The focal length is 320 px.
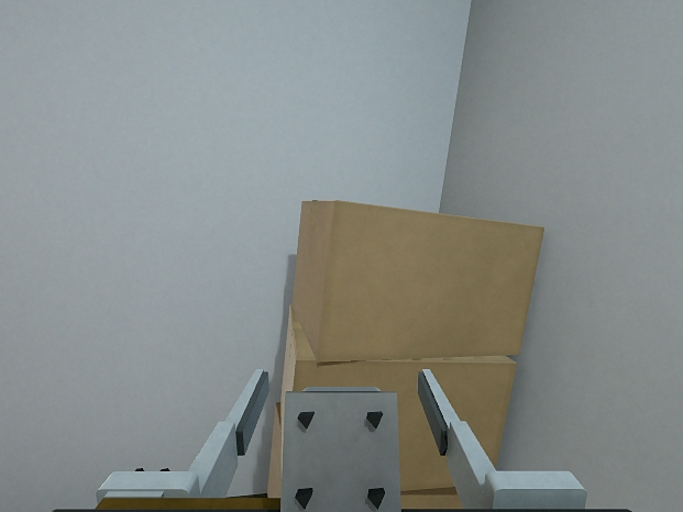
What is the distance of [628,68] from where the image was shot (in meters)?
0.570

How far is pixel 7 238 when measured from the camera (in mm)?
901

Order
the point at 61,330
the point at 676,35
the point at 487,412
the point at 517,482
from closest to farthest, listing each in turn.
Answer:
the point at 517,482 < the point at 676,35 < the point at 487,412 < the point at 61,330

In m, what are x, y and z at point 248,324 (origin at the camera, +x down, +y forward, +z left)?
(0.236, 1.088, 0.319)

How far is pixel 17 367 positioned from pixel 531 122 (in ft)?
5.258

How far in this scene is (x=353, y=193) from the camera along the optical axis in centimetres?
109.6

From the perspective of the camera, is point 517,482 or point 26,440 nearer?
point 517,482

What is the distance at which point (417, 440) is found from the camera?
2.190 feet

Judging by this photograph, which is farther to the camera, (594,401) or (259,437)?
(259,437)

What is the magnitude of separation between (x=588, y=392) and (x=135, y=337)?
3.945ft

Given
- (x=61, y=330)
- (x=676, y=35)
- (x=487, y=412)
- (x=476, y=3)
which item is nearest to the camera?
(x=676, y=35)

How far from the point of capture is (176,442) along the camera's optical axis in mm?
1099

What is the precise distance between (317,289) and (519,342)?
486 millimetres

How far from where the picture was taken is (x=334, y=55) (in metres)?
1.011

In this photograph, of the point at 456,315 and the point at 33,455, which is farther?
the point at 33,455

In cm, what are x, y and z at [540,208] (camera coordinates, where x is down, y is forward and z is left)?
(-11.2, 73.4, -46.8)

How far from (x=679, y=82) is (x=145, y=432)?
158.6cm

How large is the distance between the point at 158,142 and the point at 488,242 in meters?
0.950

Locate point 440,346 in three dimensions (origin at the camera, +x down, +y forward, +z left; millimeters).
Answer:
(190, 659, -208)

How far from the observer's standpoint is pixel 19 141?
87.1 cm

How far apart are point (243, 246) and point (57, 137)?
57.9 cm

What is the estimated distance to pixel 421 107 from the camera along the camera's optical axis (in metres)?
1.100

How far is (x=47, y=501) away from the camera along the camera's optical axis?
1.038 m
